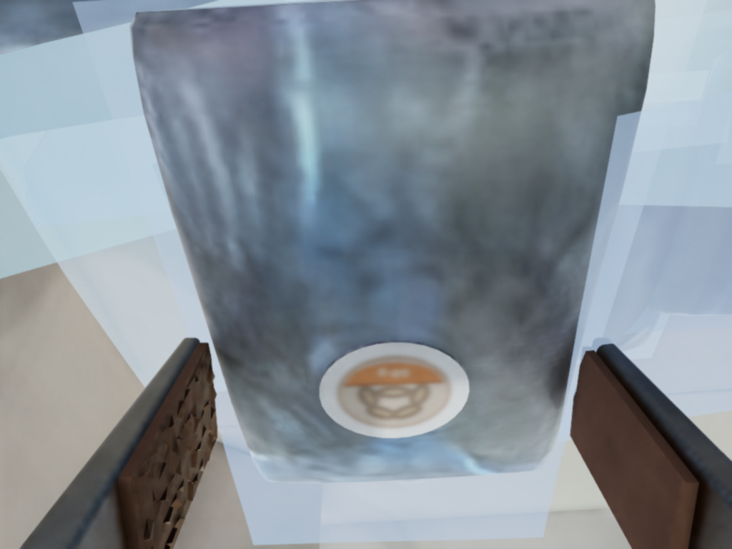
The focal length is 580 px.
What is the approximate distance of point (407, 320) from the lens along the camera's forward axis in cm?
12.0

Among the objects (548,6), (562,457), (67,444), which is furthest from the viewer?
(562,457)

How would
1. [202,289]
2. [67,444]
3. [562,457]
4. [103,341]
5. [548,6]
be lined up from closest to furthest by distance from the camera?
[548,6]
[202,289]
[67,444]
[103,341]
[562,457]

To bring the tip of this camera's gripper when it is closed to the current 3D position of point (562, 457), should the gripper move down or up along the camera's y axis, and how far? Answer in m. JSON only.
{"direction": "down", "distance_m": 0.051}

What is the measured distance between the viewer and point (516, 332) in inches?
4.90

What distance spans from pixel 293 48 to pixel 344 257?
3.8 cm

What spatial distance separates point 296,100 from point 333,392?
2.69 inches

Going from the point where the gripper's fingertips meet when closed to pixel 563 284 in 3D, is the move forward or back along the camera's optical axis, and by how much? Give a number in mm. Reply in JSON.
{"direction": "back", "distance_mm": 21}

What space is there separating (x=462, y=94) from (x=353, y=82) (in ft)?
0.06

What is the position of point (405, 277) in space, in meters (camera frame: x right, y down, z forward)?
(0.008, 0.001, 0.112)

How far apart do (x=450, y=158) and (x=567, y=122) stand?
2.0cm

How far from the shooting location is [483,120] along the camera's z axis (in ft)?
0.31

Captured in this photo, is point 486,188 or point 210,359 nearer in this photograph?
point 486,188

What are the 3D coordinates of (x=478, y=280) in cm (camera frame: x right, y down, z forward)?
(2.2, 0.1, 11.4)

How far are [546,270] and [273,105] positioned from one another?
0.198 ft

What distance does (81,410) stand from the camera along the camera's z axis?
173 mm

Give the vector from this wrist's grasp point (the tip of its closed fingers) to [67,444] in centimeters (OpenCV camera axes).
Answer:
(-9.1, 2.1, 2.6)

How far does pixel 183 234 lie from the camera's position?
4.46 inches

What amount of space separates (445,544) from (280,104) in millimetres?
256

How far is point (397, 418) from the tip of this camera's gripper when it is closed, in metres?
0.007

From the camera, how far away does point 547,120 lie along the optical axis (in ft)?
0.31

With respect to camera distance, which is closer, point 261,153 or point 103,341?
point 261,153

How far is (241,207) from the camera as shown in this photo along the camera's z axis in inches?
4.09

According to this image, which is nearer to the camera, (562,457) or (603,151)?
(603,151)

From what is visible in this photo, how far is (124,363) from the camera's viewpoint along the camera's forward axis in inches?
7.85

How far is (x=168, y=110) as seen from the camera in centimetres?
9.6

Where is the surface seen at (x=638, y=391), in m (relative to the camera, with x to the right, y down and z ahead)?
(0.053, 0.023, 0.113)
